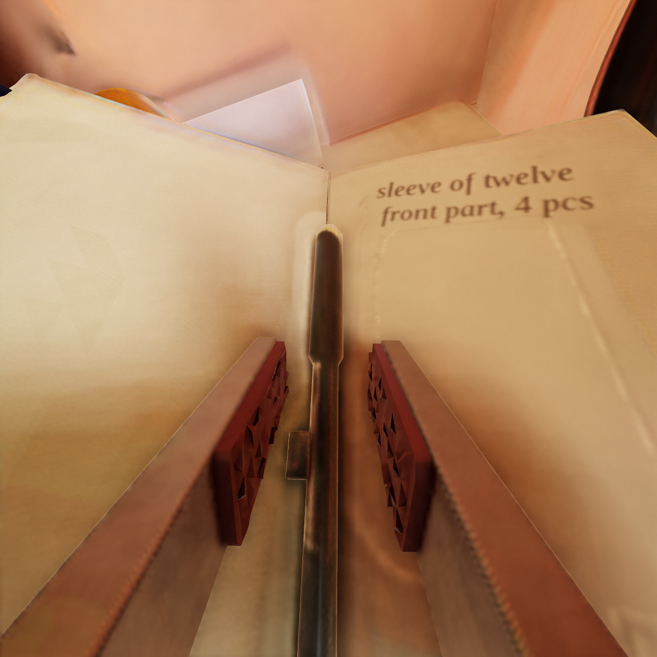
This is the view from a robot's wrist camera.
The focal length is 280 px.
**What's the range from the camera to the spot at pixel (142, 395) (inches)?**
About 3 inches.

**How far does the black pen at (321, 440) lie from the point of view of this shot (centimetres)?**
Estimated at 8 centimetres.

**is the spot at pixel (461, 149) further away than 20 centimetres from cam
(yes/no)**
No

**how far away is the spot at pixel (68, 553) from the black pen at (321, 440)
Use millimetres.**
Roughly 61 millimetres in a straight line.

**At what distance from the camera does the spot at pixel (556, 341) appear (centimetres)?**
It's about 8 centimetres away.

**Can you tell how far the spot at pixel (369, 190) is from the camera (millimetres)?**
That's 136 millimetres.

